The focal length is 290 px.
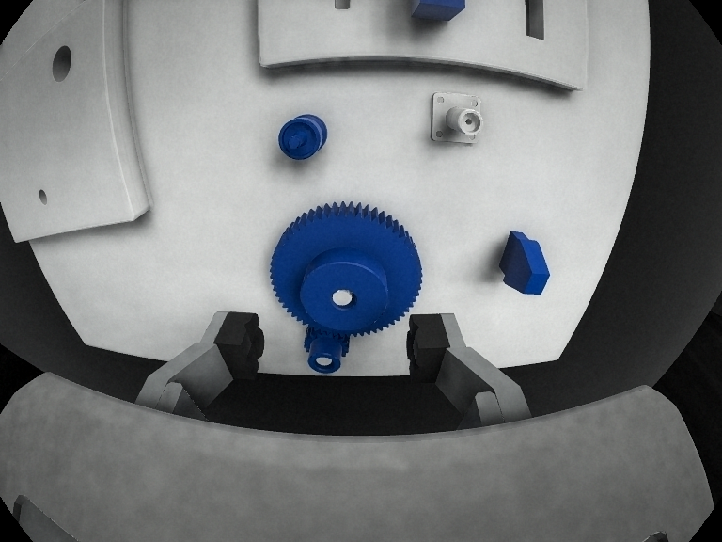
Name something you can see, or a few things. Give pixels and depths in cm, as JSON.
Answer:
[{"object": "small blue block", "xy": [528, 258], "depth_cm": 9.9}, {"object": "large blue toothed disc", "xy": [360, 242], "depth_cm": 10.8}, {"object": "small blue gear", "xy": [335, 344], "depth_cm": 13.3}]

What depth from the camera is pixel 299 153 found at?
8.7 cm

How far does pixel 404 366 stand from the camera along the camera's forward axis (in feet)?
0.54

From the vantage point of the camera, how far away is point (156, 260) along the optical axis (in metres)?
0.12

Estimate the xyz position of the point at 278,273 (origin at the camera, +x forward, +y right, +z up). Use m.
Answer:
(0.116, -0.033, -0.001)

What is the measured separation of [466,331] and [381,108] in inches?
4.59

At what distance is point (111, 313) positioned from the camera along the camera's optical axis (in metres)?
0.15

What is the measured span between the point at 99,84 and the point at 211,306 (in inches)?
4.75

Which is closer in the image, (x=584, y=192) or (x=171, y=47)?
(x=171, y=47)

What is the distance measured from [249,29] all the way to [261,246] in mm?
87

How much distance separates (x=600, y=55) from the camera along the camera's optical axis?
6.7 cm

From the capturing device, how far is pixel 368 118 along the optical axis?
0.09m

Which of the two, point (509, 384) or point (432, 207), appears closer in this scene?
point (509, 384)

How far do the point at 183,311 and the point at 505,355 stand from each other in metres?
0.19

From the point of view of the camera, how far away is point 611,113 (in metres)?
0.08

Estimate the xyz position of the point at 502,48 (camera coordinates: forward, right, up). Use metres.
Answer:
(0.068, 0.046, 0.073)

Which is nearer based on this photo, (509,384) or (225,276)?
(509,384)

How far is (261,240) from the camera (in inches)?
4.68
